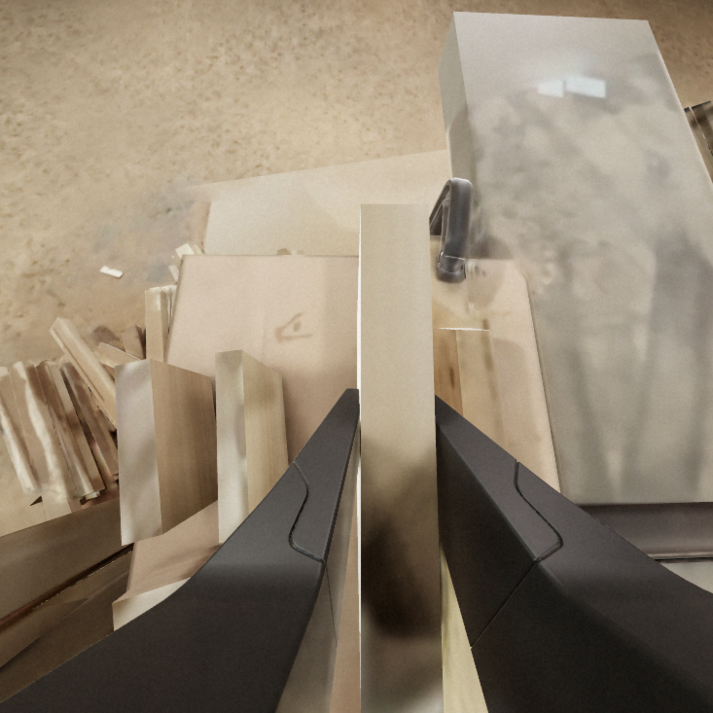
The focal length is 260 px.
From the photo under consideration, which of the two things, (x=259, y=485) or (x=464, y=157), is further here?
(x=464, y=157)

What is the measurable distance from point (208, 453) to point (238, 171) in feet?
5.283

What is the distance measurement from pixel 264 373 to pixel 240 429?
0.059m

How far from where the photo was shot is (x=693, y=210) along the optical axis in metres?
0.348

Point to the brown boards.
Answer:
(16, 635)

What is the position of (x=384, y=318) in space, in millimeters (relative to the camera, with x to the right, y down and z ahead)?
(7, -9, 61)

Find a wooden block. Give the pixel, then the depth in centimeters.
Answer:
[394,540], 5.6 centimeters

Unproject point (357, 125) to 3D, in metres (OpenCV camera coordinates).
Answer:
(0.003, -1.281, 1.455)

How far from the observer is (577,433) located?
27.1cm

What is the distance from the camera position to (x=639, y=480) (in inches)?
10.31

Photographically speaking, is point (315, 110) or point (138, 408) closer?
point (138, 408)

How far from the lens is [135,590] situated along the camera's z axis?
174mm

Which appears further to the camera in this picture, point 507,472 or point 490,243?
point 490,243

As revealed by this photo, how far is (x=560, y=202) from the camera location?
1.124 feet

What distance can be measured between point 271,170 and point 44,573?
1.670 meters

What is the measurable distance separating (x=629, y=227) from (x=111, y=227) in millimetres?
1839

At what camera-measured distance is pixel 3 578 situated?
19.37 inches

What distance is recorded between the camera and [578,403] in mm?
279

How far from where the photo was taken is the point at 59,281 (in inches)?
46.02
